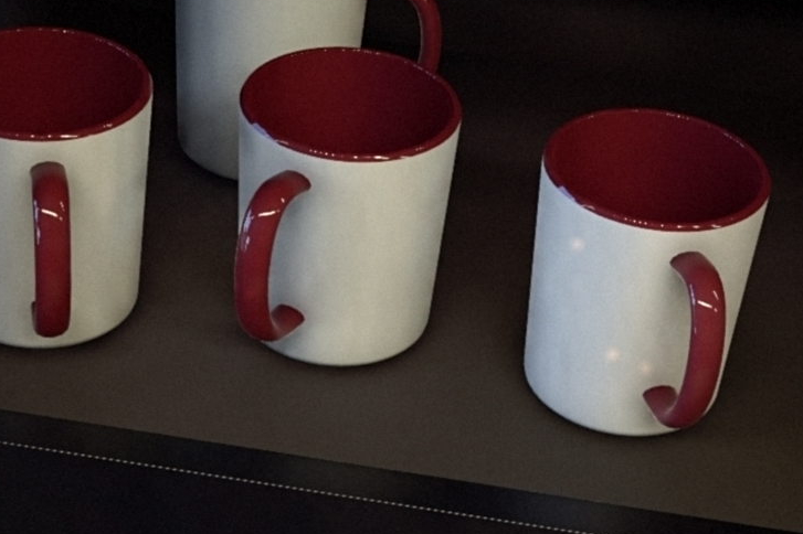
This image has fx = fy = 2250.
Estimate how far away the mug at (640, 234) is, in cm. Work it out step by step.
Actual span ≈ 12.2 cm
Edge pixels: (592, 429), (671, 111)
Apparent span = √((671 - 592)² + (429 - 111)²) = 328 px
Distance = focal length · actual span / apparent span = 2250 · 12.2 / 328 = 83.7 cm
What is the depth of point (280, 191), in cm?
78.9
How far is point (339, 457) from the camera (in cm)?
81.1
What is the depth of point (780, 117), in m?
1.039
